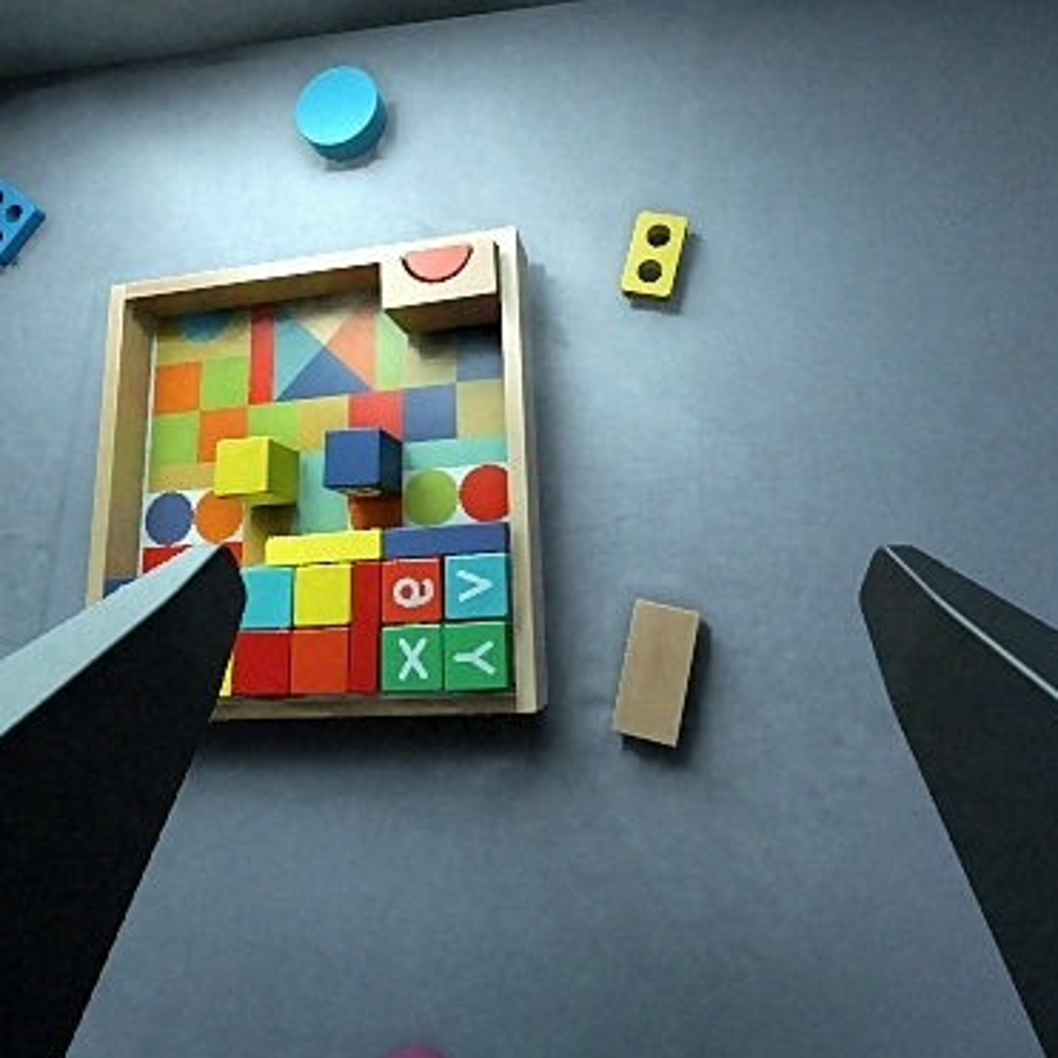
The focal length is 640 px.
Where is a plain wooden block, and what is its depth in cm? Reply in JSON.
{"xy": [671, 640], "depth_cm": 28.8}
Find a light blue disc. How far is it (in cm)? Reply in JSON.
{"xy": [335, 132], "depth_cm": 36.6}
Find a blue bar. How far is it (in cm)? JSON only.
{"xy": [434, 540], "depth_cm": 29.3}
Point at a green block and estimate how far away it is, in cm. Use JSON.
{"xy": [491, 648], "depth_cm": 28.0}
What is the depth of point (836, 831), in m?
0.277
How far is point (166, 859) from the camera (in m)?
0.327
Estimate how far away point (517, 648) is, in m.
0.285
